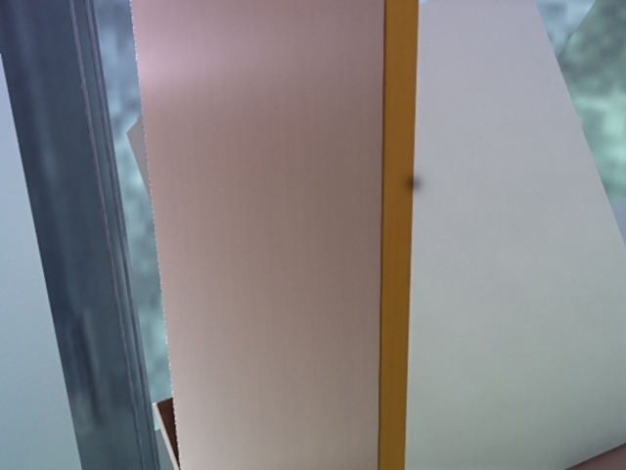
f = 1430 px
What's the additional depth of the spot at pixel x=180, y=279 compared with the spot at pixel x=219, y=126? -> The spot at pixel x=180, y=279 is 9.1 cm farther back.
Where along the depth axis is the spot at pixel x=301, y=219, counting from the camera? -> That's 39.7 cm.
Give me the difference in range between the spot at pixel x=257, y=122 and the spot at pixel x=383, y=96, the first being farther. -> Something like 7.8 cm.
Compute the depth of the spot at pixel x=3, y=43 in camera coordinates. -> Roughly 94.5 cm.
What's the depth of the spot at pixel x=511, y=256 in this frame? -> It's roughly 57.8 cm from the lens.
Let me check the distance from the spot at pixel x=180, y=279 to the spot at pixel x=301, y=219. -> That's roughly 13.9 cm.
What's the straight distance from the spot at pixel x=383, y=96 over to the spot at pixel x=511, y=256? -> About 26.2 cm, straight-line.
